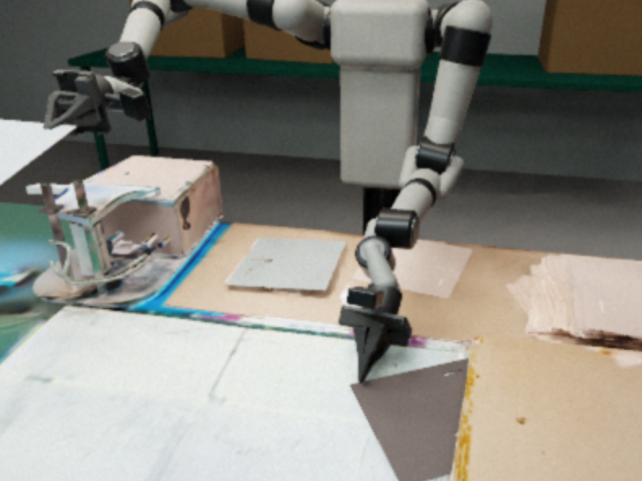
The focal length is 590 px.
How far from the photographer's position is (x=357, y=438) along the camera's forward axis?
0.775m

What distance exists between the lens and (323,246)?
124.1cm

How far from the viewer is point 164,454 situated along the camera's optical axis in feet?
2.496

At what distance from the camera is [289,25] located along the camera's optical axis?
1.165m

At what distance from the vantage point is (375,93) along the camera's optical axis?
127.9 centimetres

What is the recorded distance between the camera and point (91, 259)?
1.054 metres

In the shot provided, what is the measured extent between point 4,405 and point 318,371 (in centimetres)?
44.5

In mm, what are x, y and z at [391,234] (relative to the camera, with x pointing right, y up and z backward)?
(112, 10, -927)

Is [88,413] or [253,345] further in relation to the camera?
[253,345]

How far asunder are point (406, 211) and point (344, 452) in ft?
1.256

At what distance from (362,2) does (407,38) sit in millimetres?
115

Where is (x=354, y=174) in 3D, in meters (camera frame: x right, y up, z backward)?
(0.079, 0.154, -1.375)

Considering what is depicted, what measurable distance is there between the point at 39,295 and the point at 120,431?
0.412m

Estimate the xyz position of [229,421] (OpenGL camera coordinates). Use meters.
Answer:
(-0.124, -0.248, -0.809)

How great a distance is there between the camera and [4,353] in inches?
38.24

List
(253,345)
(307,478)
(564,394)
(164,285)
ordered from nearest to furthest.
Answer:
(307,478) → (564,394) → (253,345) → (164,285)

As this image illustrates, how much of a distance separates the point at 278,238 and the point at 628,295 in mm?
697

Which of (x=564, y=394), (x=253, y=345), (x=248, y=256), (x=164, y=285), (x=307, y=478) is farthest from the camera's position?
(x=248, y=256)

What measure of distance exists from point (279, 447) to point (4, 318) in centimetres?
59.8

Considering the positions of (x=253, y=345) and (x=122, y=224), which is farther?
(x=122, y=224)

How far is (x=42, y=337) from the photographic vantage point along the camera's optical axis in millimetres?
986

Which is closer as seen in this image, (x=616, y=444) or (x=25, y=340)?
(x=616, y=444)

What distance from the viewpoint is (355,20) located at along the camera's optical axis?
119.4cm
